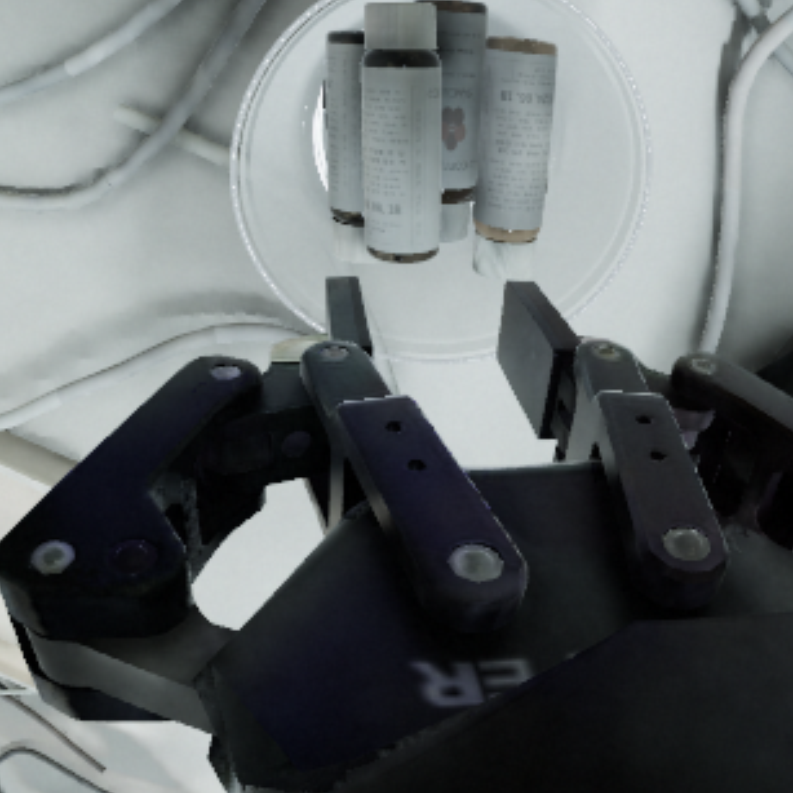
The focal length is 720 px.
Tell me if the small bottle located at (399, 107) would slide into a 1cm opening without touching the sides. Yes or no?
no
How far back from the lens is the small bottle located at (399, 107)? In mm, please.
194mm
